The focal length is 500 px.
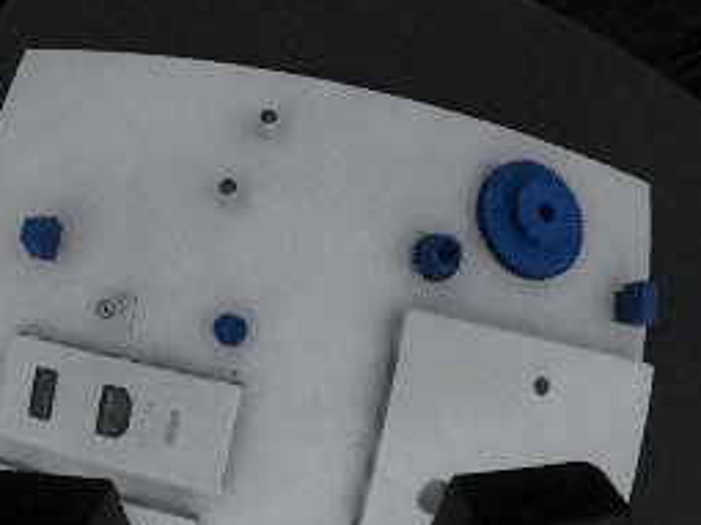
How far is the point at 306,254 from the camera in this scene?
0.767ft

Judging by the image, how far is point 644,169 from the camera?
0.959ft

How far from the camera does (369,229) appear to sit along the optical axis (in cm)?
24.1

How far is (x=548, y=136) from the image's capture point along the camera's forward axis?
282 millimetres

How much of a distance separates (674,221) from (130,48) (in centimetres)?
35.3

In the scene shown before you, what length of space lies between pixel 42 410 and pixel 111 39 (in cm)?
21.0

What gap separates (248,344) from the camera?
0.22m

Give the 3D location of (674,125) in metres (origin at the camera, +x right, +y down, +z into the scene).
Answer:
(0.239, -0.104, 0.308)

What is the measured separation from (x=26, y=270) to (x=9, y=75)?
0.419 feet

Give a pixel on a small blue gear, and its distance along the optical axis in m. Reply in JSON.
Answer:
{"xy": [441, 246], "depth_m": 0.236}

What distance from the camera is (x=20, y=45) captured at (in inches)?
9.43

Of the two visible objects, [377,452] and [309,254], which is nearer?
[377,452]

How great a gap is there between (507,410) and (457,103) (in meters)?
0.17

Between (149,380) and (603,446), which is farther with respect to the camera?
(603,446)

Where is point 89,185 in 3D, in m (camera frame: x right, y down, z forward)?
(-0.127, -0.041, 0.223)

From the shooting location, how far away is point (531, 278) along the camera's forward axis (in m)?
0.25

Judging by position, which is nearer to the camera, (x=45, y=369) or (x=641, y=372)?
(x=45, y=369)

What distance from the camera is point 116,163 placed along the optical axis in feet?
0.75
